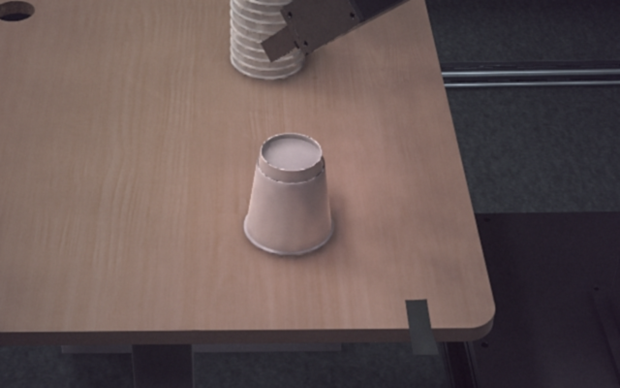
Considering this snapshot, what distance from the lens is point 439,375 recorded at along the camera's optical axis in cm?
210.3

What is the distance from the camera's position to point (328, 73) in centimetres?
144.6

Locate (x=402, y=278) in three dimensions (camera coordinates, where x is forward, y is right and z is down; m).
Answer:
(1.182, 0.088, 0.080)

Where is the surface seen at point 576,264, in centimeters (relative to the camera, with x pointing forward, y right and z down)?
(169.6, 36.2, 9.5)

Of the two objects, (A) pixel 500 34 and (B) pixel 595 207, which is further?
(A) pixel 500 34

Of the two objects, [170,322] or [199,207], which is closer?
[170,322]

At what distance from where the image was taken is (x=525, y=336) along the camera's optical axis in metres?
1.587

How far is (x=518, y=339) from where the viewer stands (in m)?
1.583

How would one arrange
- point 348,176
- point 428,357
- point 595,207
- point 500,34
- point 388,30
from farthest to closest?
point 500,34
point 595,207
point 428,357
point 388,30
point 348,176

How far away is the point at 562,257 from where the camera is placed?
170.5 cm

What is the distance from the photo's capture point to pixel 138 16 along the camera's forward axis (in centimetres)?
152.5

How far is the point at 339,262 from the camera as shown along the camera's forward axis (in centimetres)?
119.6

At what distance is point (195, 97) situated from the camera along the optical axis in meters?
1.399

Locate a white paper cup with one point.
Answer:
(289,219)

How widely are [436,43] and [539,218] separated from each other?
122.1cm

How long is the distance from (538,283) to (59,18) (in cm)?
70.8

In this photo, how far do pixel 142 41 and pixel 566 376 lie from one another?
25.85 inches

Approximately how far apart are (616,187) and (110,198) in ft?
4.951
